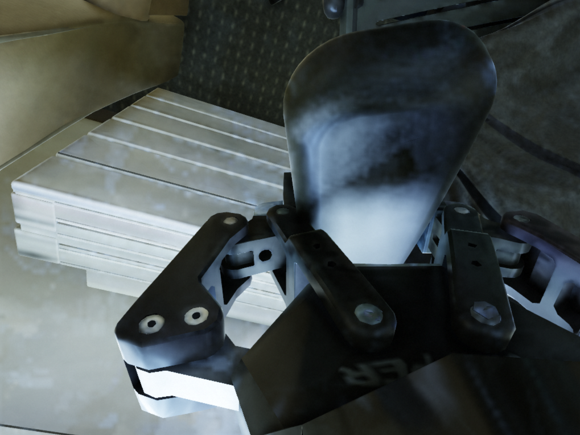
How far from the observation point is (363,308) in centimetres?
7.7

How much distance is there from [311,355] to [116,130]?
0.502m

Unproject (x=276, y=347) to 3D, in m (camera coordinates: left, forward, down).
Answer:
(0.003, 0.077, 0.028)

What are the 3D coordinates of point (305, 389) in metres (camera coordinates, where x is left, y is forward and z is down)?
(-0.003, 0.067, 0.033)

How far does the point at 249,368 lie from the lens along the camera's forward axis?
0.072 m

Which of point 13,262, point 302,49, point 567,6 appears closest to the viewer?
point 567,6

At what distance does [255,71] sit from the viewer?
2.735 ft

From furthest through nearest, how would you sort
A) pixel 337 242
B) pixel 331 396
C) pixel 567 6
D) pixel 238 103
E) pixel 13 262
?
pixel 238 103
pixel 13 262
pixel 567 6
pixel 337 242
pixel 331 396

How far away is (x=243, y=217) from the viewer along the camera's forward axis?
12.2 cm

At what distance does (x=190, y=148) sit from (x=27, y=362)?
316mm

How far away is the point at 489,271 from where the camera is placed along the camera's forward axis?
0.290ft

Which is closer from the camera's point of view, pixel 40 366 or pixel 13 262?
pixel 40 366

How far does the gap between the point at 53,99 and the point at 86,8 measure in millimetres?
116

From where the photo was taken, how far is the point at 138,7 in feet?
1.507

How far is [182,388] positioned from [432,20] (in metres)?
0.097

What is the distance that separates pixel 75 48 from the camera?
340 millimetres

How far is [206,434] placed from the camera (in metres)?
0.317

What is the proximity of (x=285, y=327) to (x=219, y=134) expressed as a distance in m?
0.549

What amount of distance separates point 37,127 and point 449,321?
370 millimetres

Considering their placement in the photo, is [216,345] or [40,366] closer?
[216,345]

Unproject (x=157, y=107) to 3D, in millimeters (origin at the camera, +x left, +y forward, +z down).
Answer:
(229, 608, -190)

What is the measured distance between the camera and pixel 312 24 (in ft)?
2.577
